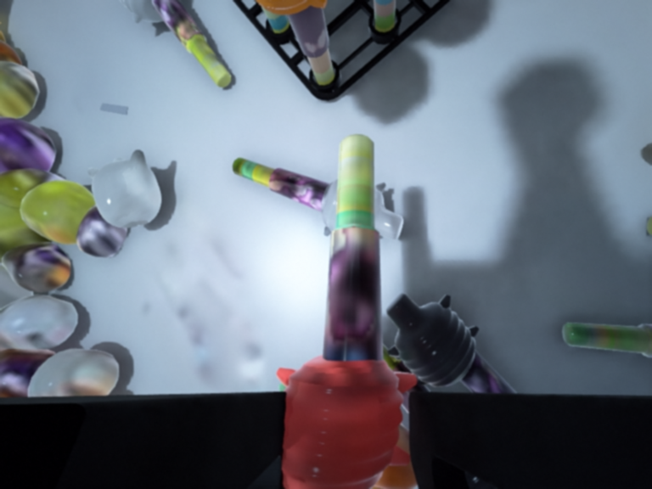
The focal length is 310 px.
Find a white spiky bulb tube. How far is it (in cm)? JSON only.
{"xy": [289, 182], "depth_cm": 13.4}
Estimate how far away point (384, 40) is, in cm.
14.3
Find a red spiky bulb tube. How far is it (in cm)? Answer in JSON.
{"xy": [362, 395], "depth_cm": 5.5}
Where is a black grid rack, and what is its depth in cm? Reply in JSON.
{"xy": [322, 94], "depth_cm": 14.6}
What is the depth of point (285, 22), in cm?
14.8
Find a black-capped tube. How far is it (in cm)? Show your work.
Location: (424, 328)
Endpoints: (418, 378), (476, 326)
Apparent span = √((476 - 418)² + (378 - 326)²) = 78 px
True span ≈ 3.0 cm
Distance from the camera = focal length · true span / apparent span = 310 · 3.0 / 78 = 11.9 cm
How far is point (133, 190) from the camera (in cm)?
14.2
